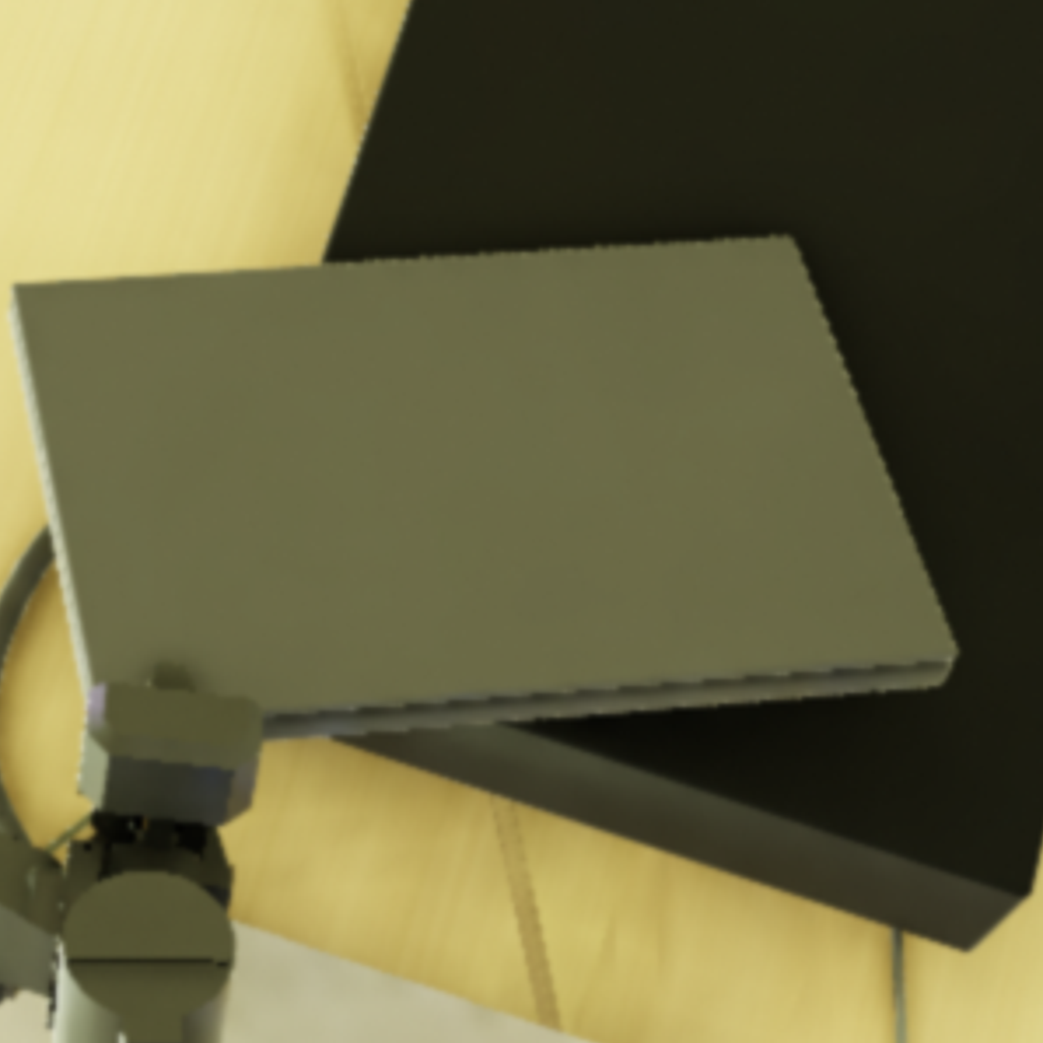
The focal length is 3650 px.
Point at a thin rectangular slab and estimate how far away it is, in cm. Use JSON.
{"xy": [260, 411], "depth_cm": 147.0}
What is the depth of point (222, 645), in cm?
138.7
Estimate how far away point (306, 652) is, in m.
1.388
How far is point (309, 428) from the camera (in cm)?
146.6
